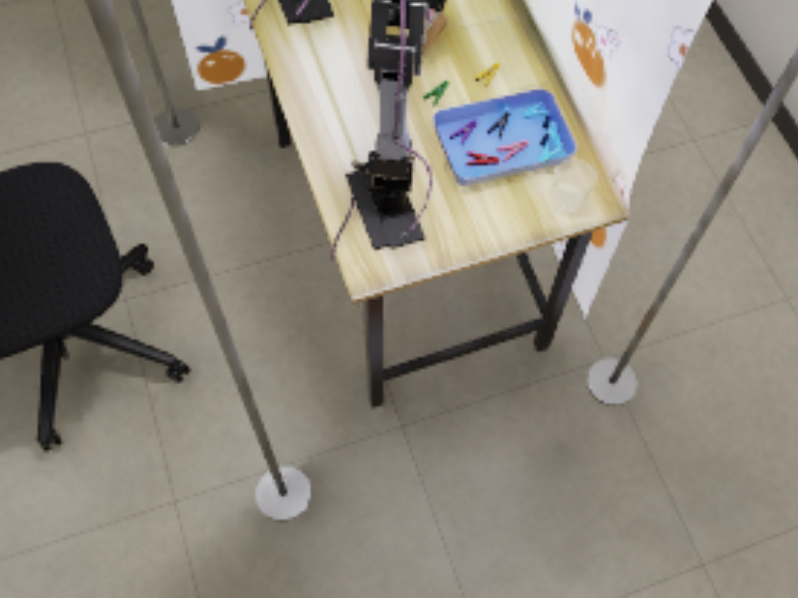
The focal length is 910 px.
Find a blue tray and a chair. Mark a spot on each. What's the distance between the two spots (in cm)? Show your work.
Blue tray: pixel (480, 134), depth ≈ 196.2 cm
Chair: pixel (13, 224), depth ≈ 207.1 cm
Offset across the image ≈ 107.2 cm
Depth offset = 207.1 − 196.2 = 10.9 cm
Distance = √(offset across the image² + depth offset²) = √(107.2² + 10.9²) = 107.8 cm
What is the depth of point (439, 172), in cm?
191.4
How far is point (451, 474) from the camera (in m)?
2.378
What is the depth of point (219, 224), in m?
2.670
